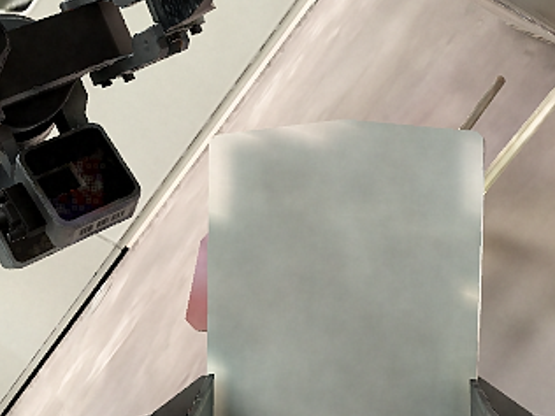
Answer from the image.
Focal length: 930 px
[request] For the point at [81, 178] and the hair accessory packet at [295, 299], whose distance to the camera is larger?
[reply] the point at [81, 178]
[request] which is nearer, the point at [257, 123] or the point at [332, 99]
[reply] the point at [332, 99]
[request] How far back from the lens is the point at [190, 399]? No need to be exact. Say it as you would aloud.
[reply] seventeen centimetres
[request] Which is farther away in this picture, the point at [248, 102] or the point at [406, 360]?
[reply] the point at [248, 102]
[request] How far is the point at [167, 250] from where the picture was taken? No need to be exact. Say it as you would aloud.
[reply] one hundred forty-seven centimetres
